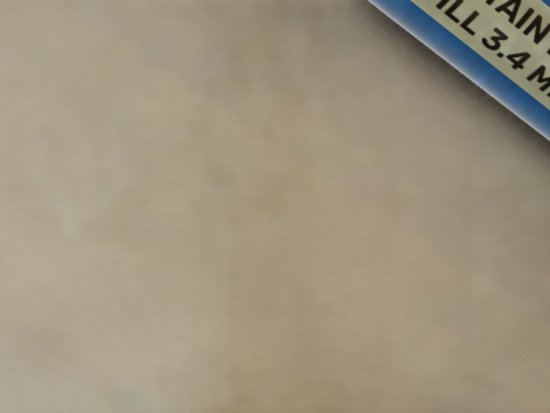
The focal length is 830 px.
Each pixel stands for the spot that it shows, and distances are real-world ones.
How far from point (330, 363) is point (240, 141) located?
0.079 feet

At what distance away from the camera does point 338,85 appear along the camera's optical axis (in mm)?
71

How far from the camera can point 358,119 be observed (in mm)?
72

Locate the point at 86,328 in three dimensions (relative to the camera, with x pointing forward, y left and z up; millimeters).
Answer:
(81, 18, -12)

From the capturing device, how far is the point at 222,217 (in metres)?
0.076

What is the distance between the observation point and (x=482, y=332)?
0.079 meters

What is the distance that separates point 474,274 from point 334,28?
0.087ft

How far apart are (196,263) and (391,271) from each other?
0.060 ft

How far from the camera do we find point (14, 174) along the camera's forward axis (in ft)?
0.247

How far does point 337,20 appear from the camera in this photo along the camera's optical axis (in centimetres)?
6.9

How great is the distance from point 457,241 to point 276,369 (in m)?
0.022

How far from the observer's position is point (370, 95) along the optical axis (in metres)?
0.071

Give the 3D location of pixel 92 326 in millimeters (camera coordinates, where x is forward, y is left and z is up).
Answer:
(81, 18, -12)

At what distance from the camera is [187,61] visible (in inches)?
2.79

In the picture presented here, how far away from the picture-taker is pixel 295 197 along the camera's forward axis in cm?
7.5

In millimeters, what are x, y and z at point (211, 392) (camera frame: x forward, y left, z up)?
(83, 6, -19)

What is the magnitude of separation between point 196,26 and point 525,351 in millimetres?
44

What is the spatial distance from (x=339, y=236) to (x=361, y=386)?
16mm
